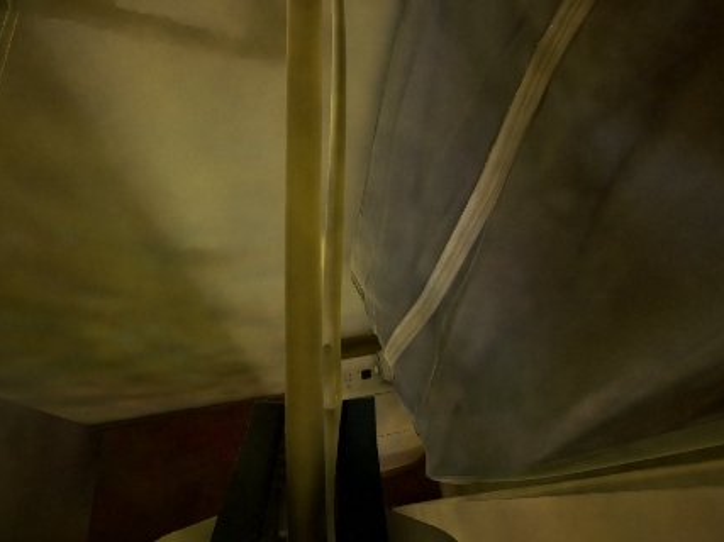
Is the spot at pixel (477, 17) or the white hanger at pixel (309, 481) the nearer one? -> The white hanger at pixel (309, 481)
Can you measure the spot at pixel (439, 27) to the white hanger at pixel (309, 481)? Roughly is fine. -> 43 centimetres
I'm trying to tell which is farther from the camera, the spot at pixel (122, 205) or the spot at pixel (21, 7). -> The spot at pixel (122, 205)
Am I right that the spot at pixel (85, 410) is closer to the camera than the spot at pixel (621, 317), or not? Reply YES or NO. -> NO
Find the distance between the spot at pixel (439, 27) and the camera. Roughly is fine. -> 38 centimetres
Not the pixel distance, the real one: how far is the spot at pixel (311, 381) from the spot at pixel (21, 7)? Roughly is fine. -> 53 centimetres
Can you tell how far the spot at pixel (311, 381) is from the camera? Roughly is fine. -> 7 centimetres
